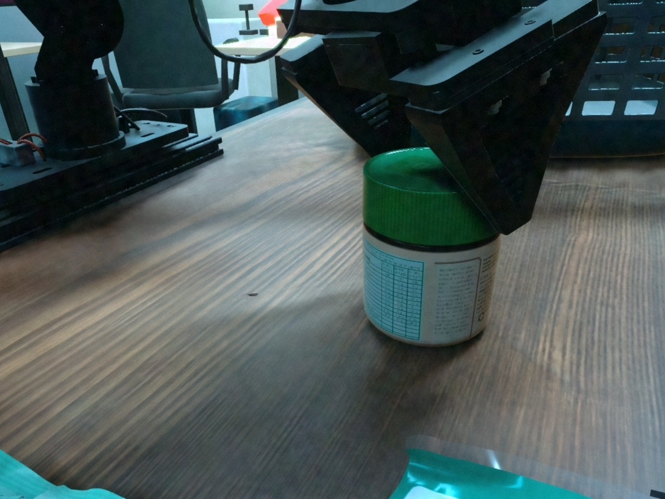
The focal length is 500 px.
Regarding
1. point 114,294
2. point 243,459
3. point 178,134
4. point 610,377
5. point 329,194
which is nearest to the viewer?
point 243,459

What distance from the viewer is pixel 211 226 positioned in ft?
1.26

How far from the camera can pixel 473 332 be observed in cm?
24.7

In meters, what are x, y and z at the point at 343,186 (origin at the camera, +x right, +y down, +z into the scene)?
(0.009, -0.056, 0.453)

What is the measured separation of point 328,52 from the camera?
195 mm

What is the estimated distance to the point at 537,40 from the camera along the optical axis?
155 millimetres

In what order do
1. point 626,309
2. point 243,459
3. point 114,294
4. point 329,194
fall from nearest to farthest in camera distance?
point 243,459, point 626,309, point 114,294, point 329,194

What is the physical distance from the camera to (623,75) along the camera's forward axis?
1.441 feet

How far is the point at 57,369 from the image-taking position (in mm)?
242

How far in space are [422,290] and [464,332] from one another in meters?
0.03

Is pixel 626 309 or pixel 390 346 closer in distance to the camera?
pixel 390 346

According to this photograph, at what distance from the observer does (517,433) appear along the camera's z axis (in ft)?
0.66

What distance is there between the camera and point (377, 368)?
0.778 ft

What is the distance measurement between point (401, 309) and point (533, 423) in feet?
0.24

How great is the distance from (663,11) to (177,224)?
0.42m

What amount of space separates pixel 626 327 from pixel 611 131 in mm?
274

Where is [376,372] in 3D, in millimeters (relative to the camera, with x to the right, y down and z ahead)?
(20, 57, 235)

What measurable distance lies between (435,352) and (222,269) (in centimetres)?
15.0

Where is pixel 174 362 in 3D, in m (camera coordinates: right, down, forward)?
(-0.078, 0.055, 0.245)

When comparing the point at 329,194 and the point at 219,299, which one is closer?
the point at 219,299

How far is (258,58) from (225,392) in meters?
0.14

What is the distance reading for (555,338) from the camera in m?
0.25

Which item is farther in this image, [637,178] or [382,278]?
[637,178]
